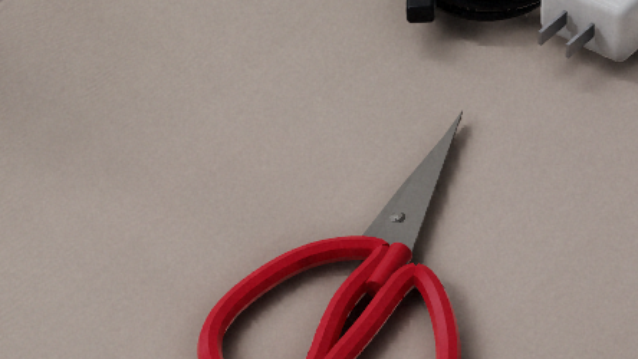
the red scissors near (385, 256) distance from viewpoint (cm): 65.5
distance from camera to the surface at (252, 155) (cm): 71.1
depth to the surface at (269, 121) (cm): 72.5
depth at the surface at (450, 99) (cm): 72.6
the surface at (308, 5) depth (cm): 77.6
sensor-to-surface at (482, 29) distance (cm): 75.6
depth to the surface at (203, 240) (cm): 68.0
